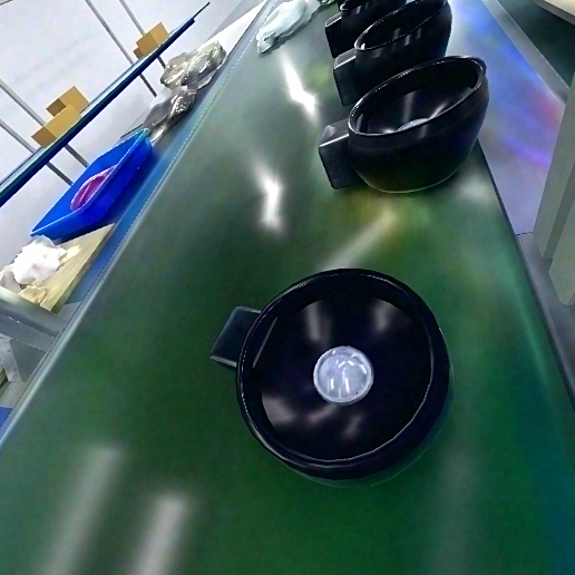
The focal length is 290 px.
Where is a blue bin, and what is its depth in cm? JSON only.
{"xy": [135, 152], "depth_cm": 55.1}
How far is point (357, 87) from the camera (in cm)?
27.4
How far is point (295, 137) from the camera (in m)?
0.324
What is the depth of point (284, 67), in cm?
50.5
